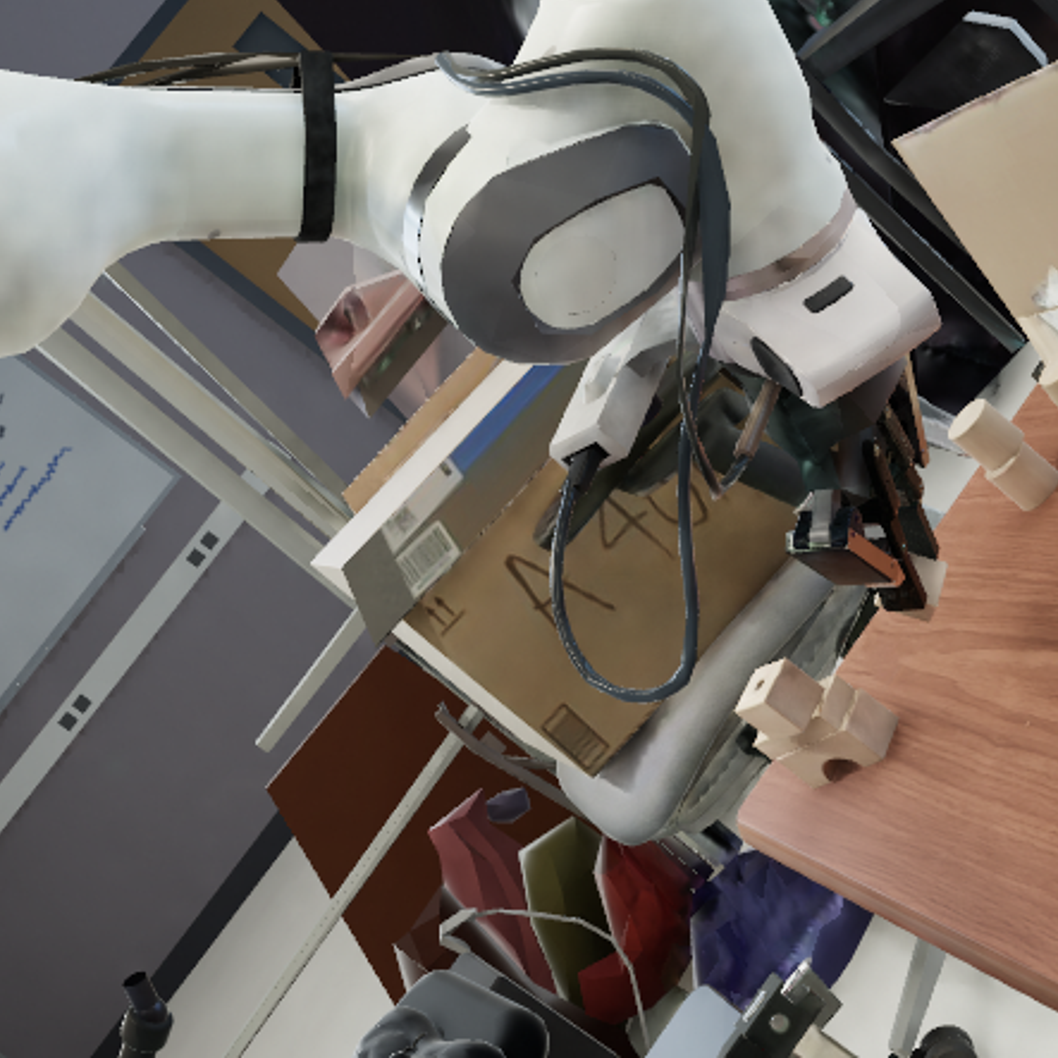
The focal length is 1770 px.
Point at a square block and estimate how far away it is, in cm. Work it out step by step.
Pixel: (779, 715)
Opposite edges: (763, 732), (796, 666)
Size in pixels = sqrt((796 - 763)**2 + (732 - 666)**2) = 74 px
True size ~ 4.1 cm
Distance = focal length * true size / size in pixels = 1770 * 4.1 / 74 = 98.1 cm
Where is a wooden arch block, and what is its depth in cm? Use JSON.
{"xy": [858, 729], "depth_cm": 92.9}
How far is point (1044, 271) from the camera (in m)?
1.062
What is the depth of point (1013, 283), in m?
1.103
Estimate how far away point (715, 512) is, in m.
1.870
